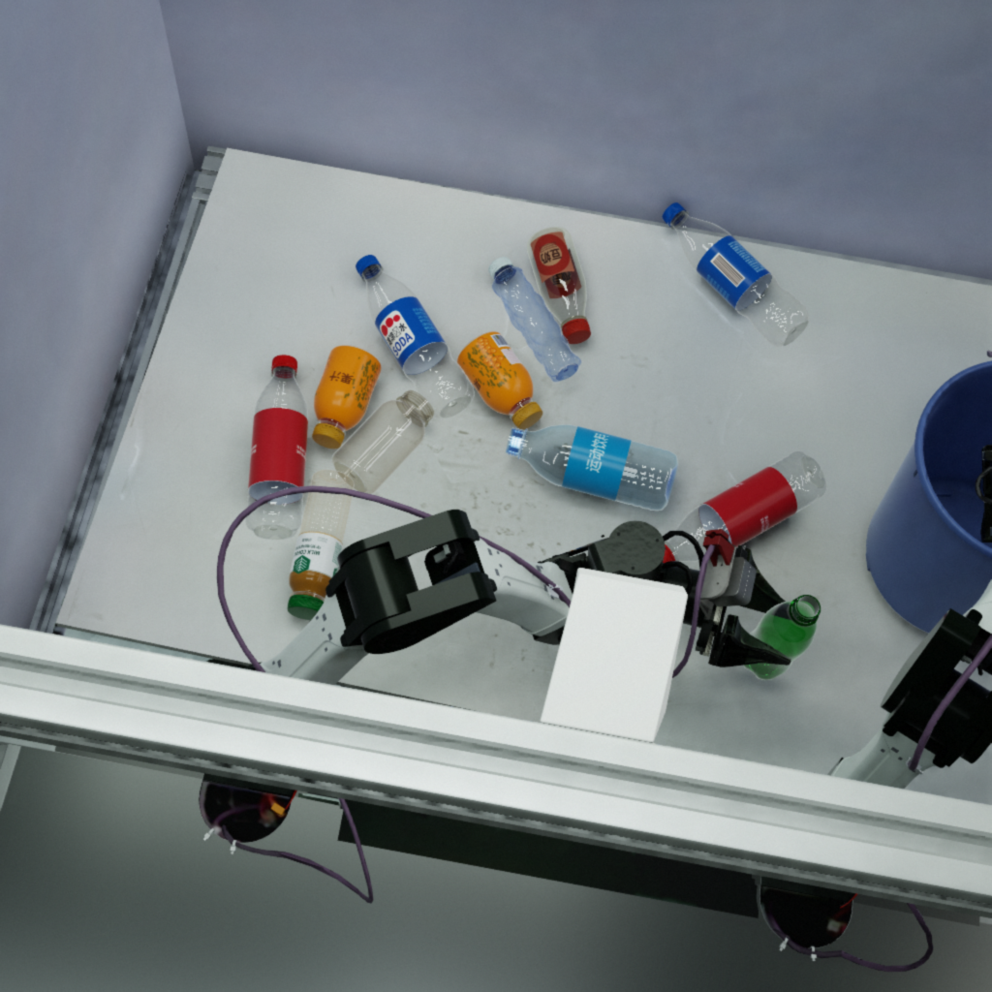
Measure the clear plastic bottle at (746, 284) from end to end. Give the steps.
Physical span ≈ 22.2 cm
Opposite edges: (676, 215), (798, 336)
Span in pixels = sqrt((798 - 676)^2 + (336 - 215)^2) = 172 px
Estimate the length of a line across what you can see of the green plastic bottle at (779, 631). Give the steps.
Physical span ≈ 5.4 cm
Opposite edges: (763, 616), (802, 653)
Span in pixels = sqrt((802 - 763)^2 + (653 - 616)^2) = 54 px
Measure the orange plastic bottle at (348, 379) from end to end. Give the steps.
Physical span ≈ 10.2 cm
Opposite edges: (332, 425), (360, 347)
Span in pixels = sqrt((360 - 332)^2 + (425 - 347)^2) = 83 px
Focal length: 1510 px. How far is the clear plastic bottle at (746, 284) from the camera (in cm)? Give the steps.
Distance = focal length * physical span / span in pixels = 1510 * 22.2 / 172 = 194.9 cm
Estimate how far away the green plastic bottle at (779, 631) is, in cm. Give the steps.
Distance = focal length * physical span / span in pixels = 1510 * 5.4 / 54 = 151.0 cm
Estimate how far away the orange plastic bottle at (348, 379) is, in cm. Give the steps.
Distance = focal length * physical span / span in pixels = 1510 * 10.2 / 83 = 185.6 cm
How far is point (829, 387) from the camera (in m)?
1.890
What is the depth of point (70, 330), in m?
1.685
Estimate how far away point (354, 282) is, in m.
1.920
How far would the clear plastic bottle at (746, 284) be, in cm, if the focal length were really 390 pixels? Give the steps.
Distance = focal length * physical span / span in pixels = 390 * 22.2 / 172 = 50.3 cm
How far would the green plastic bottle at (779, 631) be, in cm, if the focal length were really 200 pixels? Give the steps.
Distance = focal length * physical span / span in pixels = 200 * 5.4 / 54 = 20.0 cm
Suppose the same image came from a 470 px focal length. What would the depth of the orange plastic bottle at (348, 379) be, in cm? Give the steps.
Distance = focal length * physical span / span in pixels = 470 * 10.2 / 83 = 57.8 cm
